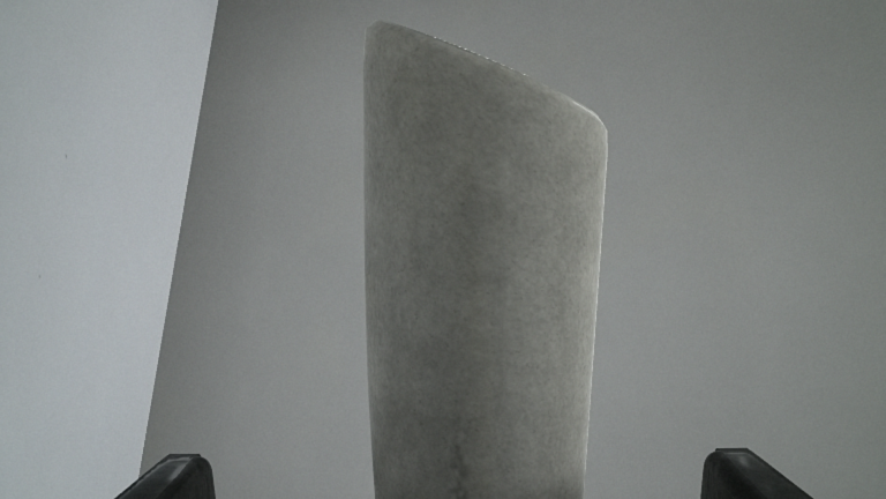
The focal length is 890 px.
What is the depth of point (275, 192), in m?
0.458
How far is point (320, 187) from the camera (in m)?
0.459
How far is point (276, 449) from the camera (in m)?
0.384
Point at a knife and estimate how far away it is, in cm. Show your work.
Pixel: (493, 334)
Edges: (364, 259), (599, 259)
Apparent size = 599 - 364 = 235 px
Actual size: about 3.4 cm
Distance from the camera = focal length * actual size / apparent size = 890 * 3.4 / 235 = 12.9 cm
